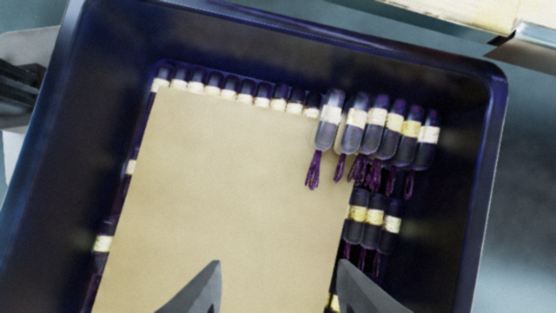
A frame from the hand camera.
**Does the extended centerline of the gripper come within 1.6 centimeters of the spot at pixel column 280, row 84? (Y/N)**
N

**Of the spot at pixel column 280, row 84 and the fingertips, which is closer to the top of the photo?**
The spot at pixel column 280, row 84

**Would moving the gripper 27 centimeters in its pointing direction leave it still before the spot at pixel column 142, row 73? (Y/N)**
Y

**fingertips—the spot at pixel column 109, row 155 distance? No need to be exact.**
Around 39 centimeters

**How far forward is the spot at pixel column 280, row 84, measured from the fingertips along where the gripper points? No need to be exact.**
Around 37 centimeters

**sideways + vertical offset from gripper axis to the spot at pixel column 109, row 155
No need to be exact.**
24 centimeters to the left and 6 centimeters down

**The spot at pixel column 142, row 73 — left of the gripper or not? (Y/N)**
Y

